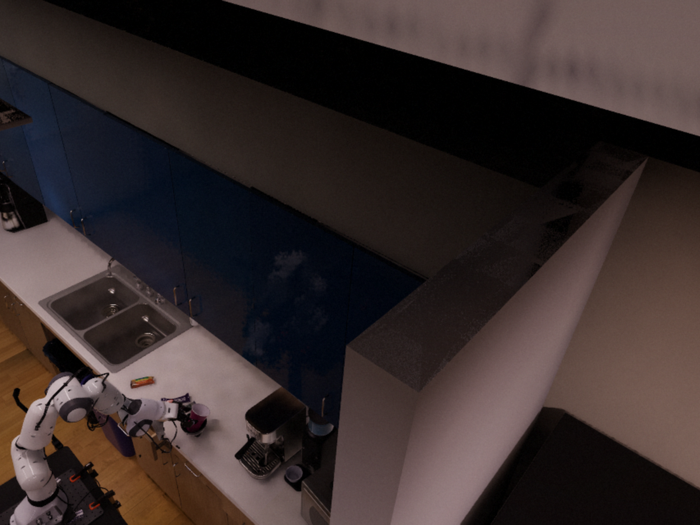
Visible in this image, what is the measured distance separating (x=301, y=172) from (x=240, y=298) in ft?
2.286

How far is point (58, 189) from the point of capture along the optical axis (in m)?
2.901

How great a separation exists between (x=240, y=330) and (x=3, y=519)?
1.321 meters

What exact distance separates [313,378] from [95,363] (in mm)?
1568

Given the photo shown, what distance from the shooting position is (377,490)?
2.840 feet

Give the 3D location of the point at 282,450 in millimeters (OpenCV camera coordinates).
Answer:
(-307, 857, 2509)

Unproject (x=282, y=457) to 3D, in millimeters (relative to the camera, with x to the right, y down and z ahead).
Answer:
(-314, 905, 2560)

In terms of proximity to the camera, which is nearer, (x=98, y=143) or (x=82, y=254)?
(x=98, y=143)

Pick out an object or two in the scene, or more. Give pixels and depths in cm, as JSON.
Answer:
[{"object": "cupboard door", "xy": [284, 239], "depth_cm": 178.2}, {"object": "cabinet door", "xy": [93, 161], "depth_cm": 247.6}]

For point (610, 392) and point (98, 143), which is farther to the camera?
point (98, 143)

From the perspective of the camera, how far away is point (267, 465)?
2509 millimetres

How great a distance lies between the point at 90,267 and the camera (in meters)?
3.644

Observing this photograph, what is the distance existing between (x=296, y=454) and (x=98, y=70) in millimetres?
1879

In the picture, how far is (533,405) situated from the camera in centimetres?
168.8

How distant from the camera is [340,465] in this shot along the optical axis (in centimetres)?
90.8

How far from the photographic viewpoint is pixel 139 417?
2.351 m

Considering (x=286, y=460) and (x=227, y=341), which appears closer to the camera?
(x=227, y=341)

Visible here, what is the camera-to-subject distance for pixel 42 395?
3817 millimetres
